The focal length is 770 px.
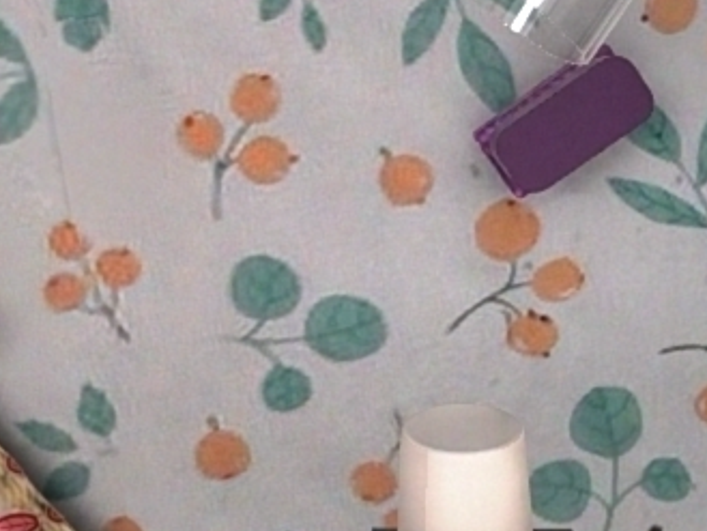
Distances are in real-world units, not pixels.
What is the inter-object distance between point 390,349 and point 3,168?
0.607 feet

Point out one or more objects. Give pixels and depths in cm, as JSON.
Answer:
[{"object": "purple block", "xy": [570, 108], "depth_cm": 27.7}]

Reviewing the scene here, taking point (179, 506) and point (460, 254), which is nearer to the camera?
point (460, 254)

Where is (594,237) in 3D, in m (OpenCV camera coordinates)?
(0.104, -0.013, 0.327)

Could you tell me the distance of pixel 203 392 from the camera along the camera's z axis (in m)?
0.356

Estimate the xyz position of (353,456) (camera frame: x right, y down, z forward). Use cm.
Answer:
(0.1, 8.6, 35.8)

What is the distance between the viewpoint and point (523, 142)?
28.1 centimetres

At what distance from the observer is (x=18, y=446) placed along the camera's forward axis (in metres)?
0.366

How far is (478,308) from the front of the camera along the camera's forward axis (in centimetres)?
33.7

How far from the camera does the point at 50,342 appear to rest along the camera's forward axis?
1.163 feet

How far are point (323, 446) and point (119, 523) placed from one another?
102 mm

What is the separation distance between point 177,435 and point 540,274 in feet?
0.588

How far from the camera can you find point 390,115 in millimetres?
320

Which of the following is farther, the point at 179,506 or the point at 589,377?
the point at 179,506

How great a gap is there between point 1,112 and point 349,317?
0.173 m

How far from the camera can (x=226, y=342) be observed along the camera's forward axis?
1.145 feet

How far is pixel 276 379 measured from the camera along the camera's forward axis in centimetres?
35.2
